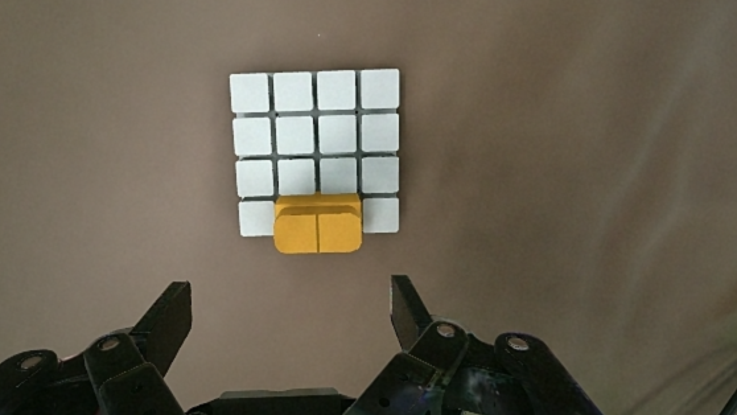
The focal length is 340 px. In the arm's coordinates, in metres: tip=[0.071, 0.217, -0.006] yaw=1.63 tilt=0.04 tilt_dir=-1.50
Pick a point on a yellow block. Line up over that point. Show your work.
Yellow block: at (338, 231)
Where the gripper would land: (305, 234)
Offset right in the picture ≈ 0.022 m
Offset up in the picture ≈ 0.002 m
Picture right, in the arm's axes = (cos(yaw), sin(yaw)) = (cos(1.63), sin(1.63)) = (-0.059, 0.998)
Picture up, in the arm's axes = (-sin(yaw), cos(yaw)) = (-0.998, -0.059)
Move = offset right * picture right + offset up * picture up = 0.022 * (-0.059, 0.998) + 0.002 * (-0.998, -0.059) = (-0.003, 0.022) m
Target = tip + move = (0.071, 0.217) + (-0.003, 0.022) = (0.068, 0.239) m
Distance to move = sqrt((-0.003)^2 + 0.022^2) = 0.022 m
Already lined up (within 0.02 m)? 0.022 >= 0.02, so no
